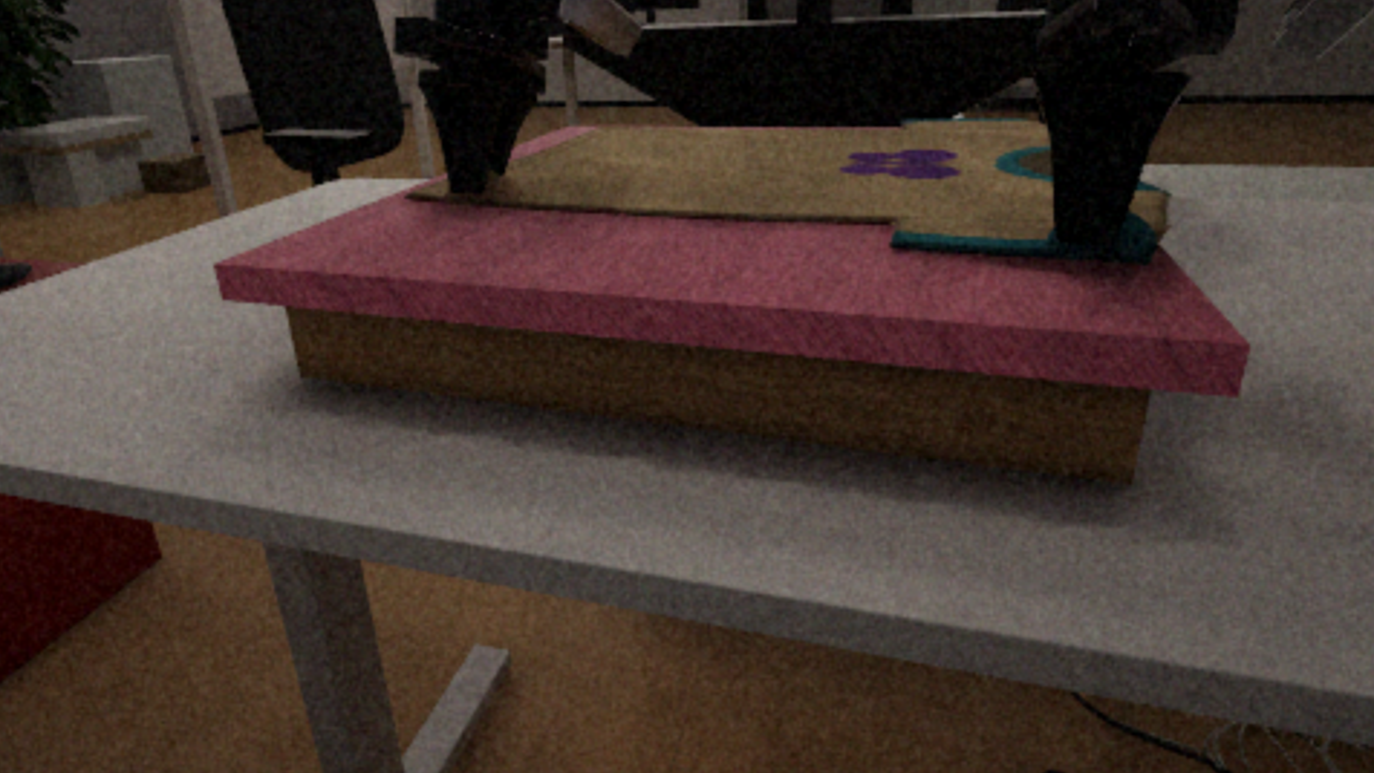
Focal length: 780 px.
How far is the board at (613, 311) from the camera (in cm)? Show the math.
Real size ≈ 44.3 cm
Opposite edges: (217, 271), (1243, 375)
Size in the image = √((1243 - 217)² + (375 - 271)²) = 1031 px
Distance = focal length × real size / size in the image = 780 × 44.3 / 1031 = 33.5 cm
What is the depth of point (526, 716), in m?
1.101
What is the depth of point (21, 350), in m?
0.494
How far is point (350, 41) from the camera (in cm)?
207.0
